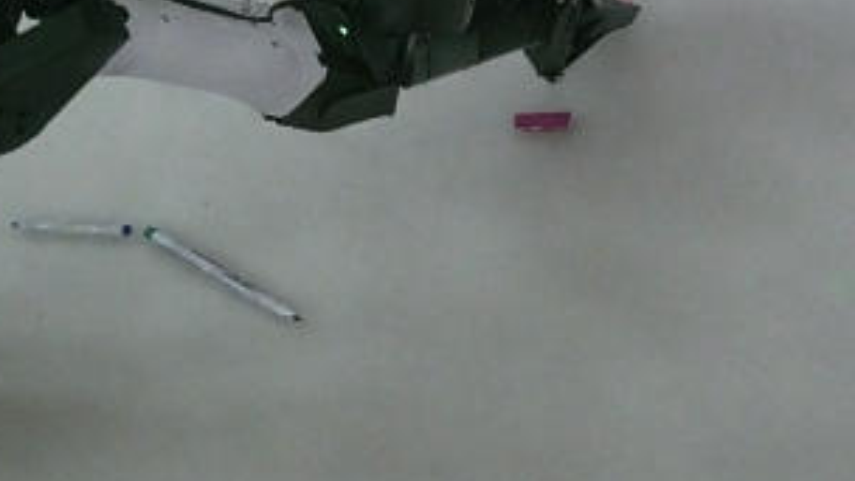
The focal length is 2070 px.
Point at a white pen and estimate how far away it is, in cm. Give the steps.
Location: (282, 308)
Endpoints: (146, 230), (300, 320)
Size in the image = √((300 − 146)² + (320 − 230)²) = 178 px
Real size ≈ 13.3 cm
Depth = focal length × real size ÷ size in the image = 2070 × 13.3 ÷ 178 = 154.7 cm
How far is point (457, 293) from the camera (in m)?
1.45
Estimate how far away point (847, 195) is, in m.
1.47
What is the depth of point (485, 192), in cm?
148.8
